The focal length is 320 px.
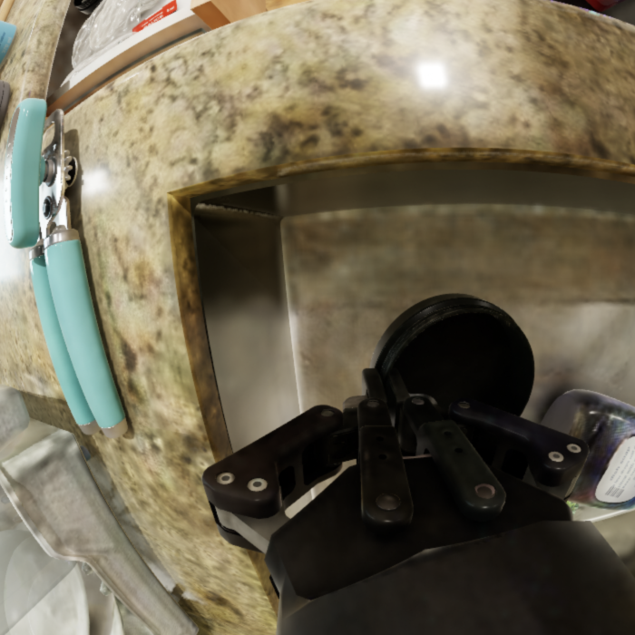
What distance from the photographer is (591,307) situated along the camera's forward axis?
0.742 ft

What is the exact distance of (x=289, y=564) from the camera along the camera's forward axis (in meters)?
0.055

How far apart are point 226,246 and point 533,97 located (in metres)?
0.179

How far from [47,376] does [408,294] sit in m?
0.318

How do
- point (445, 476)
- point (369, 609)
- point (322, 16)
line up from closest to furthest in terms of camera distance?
point (369, 609) < point (445, 476) < point (322, 16)

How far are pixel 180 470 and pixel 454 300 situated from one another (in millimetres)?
189

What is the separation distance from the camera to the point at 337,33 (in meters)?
0.100

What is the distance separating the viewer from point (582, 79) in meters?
0.077

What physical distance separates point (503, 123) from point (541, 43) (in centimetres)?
5.1

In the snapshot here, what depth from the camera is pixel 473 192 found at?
17.9 centimetres

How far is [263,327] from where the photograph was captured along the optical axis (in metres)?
0.239

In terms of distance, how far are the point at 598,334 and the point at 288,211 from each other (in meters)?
0.311

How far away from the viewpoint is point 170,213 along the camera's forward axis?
138 mm

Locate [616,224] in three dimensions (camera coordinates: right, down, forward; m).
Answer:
(0.277, -0.089, 0.200)

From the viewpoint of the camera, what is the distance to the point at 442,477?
8.0 cm

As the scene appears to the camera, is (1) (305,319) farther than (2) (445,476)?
Yes

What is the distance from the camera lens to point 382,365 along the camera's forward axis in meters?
0.162

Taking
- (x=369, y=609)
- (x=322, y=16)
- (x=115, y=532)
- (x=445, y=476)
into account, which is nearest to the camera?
(x=369, y=609)

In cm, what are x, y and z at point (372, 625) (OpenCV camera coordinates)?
(0.7, 3.9, 2.7)

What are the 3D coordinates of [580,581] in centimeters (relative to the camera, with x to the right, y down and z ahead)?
(3.4, 3.4, 2.1)

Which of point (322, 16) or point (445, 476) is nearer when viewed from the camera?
point (445, 476)

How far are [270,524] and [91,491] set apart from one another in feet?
0.659

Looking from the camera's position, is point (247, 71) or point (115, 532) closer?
point (247, 71)
